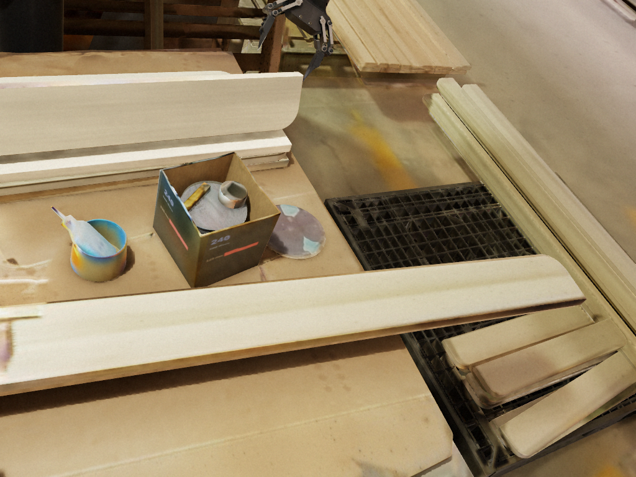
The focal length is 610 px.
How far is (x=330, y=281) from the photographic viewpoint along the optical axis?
892 millimetres

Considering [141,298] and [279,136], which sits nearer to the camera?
[141,298]

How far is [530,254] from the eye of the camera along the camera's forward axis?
2.22 metres

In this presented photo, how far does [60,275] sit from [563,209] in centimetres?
185.4

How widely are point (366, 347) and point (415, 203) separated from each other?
134.9 centimetres

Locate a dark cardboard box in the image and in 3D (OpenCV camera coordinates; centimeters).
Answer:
[195,256], at (-16.9, 2.5, 85.0)

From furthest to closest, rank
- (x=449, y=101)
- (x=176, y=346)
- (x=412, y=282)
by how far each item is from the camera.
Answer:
1. (x=449, y=101)
2. (x=412, y=282)
3. (x=176, y=346)

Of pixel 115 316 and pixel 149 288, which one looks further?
pixel 149 288

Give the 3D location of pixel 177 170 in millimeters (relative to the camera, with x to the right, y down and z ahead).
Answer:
(-204, -99, 893)

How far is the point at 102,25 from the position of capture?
1.87m

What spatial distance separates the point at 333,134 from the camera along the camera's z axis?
2558mm

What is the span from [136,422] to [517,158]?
77.20 inches

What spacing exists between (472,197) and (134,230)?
165.6 cm

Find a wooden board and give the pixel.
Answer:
[22, 188]

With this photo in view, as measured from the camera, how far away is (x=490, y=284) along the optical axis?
99.9cm

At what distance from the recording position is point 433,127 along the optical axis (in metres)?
2.84

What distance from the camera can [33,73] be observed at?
1.09 metres

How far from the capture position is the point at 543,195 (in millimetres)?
2246

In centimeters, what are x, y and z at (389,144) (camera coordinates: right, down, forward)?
(30.6, -40.5, 263.8)
